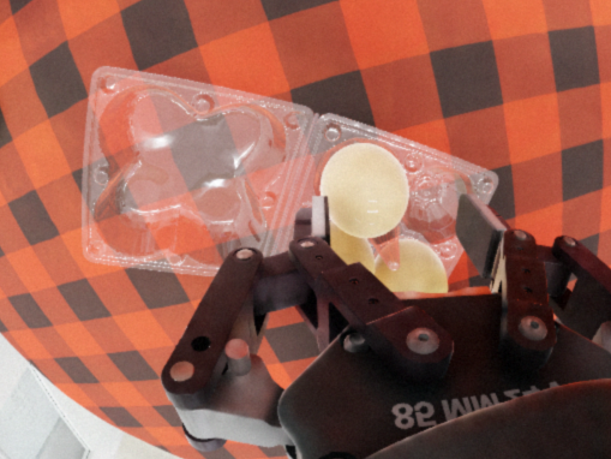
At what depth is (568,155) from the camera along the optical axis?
0.209 m

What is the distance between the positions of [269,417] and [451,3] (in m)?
0.209

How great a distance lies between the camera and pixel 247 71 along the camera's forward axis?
19.4cm

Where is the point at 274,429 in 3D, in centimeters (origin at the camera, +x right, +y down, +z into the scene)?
(-0.7, 4.3, 7.3)

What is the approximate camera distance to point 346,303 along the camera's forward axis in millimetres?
88

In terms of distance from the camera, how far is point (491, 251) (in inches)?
5.10

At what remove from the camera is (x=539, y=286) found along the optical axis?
0.086 metres

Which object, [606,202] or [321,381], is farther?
[606,202]

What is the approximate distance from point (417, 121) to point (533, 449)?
197mm

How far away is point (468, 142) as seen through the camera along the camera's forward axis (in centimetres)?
20.9

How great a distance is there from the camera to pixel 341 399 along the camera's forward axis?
70 millimetres

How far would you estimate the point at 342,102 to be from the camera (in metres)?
0.201

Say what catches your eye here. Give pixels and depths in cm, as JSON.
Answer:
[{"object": "egg", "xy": [359, 207], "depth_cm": 15.9}]

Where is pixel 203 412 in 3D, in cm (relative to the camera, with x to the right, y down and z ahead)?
(-2.3, 4.0, 7.4)

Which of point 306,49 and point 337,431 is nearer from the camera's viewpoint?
point 337,431

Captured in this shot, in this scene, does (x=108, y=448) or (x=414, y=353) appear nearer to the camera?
(x=414, y=353)

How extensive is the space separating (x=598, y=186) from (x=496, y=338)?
225 mm

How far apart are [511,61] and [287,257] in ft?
0.578
